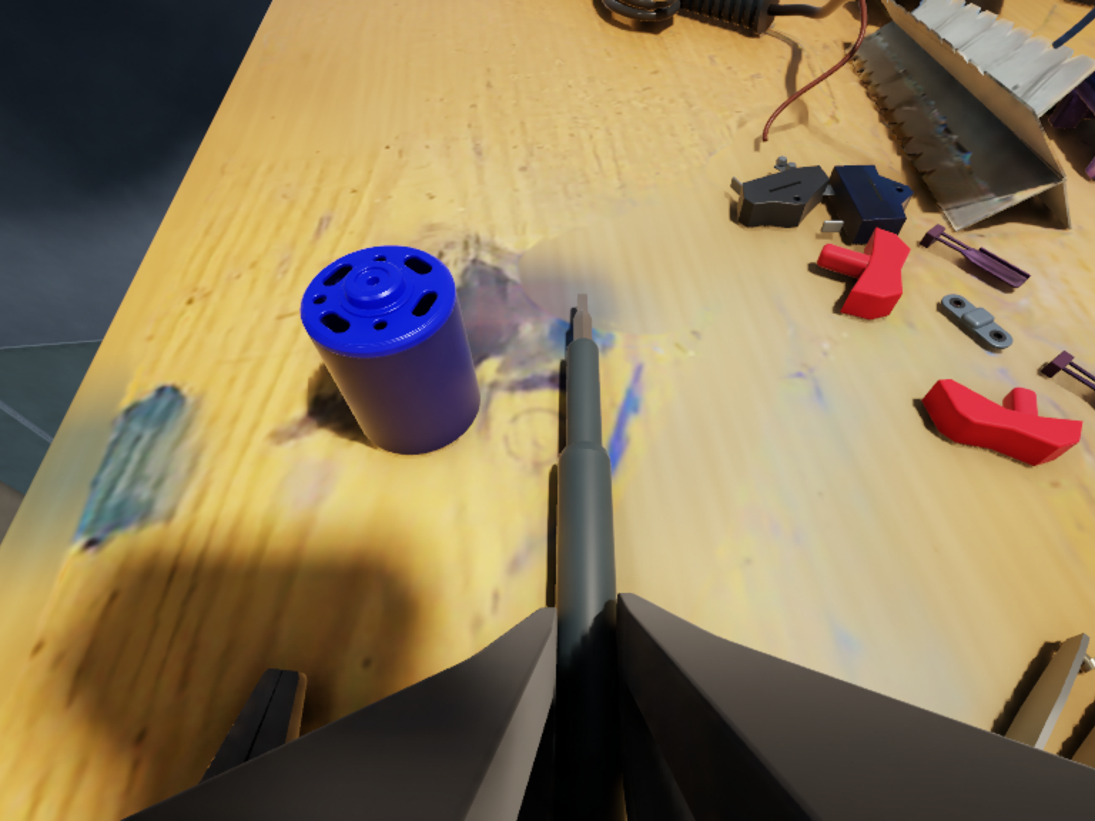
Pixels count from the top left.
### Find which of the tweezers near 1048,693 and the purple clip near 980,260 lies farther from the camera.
The purple clip

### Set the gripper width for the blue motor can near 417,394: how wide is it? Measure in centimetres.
2.6 centimetres

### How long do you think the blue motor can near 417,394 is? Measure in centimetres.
4.1 centimetres

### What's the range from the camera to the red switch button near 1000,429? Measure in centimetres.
11.3 centimetres

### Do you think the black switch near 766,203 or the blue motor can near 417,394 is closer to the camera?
The blue motor can

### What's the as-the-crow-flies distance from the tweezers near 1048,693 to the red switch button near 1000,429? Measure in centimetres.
4.9 centimetres

